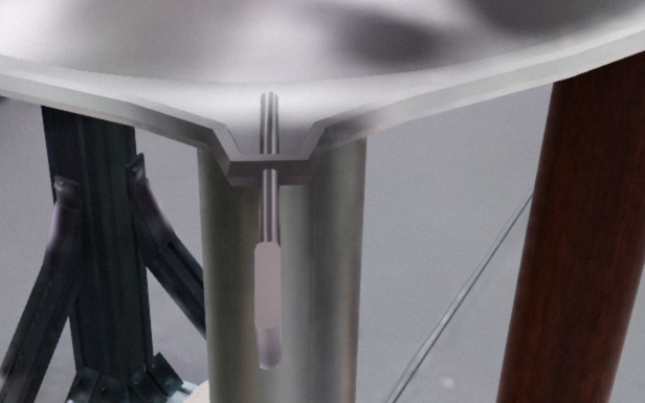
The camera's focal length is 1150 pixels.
1. quick q: point (637, 204) under 0.2 ft from the cam? Write 1 for yes and 0 for no.
0
2. How much distance separates the camera from point (48, 129)? Roughly is fine.
5 ft
3. From the camera, how far is point (83, 185)? Roughly is fine.
5 ft
